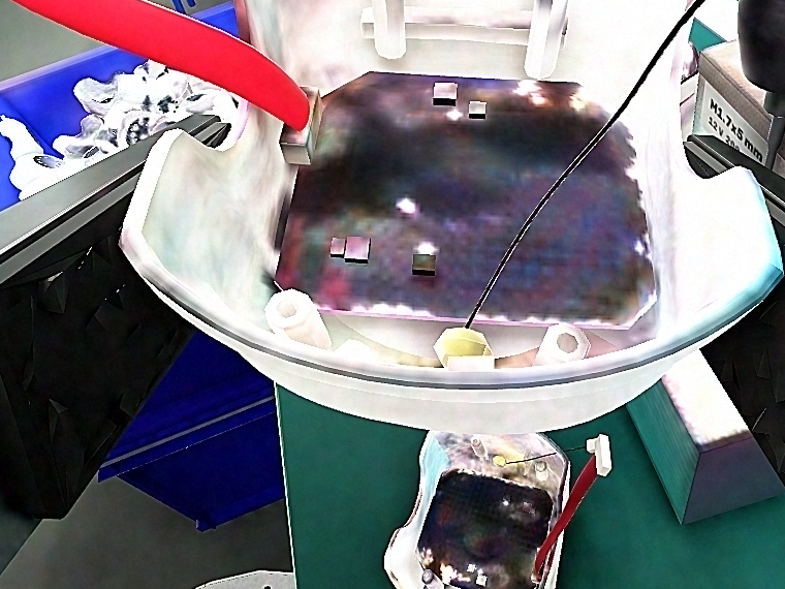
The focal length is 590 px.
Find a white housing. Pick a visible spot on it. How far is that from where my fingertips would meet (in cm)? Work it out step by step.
Where the fingertips would meet: pixel (453, 200), depth ≈ 9.2 cm
White housing: pixel (461, 550), depth ≈ 26.3 cm
Forward = object depth - fingertip depth = 26.3 - 9.2 = 17.1 cm
Right of the fingertips ≈ 0.0 cm
Down from the fingertips ≈ 14.1 cm
Distance = √(forward² + right² + down²) = √(17.1² + 0.0² + 14.1²) = 22.2 cm
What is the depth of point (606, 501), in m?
0.276
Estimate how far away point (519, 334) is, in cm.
9.3
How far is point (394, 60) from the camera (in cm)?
11.9
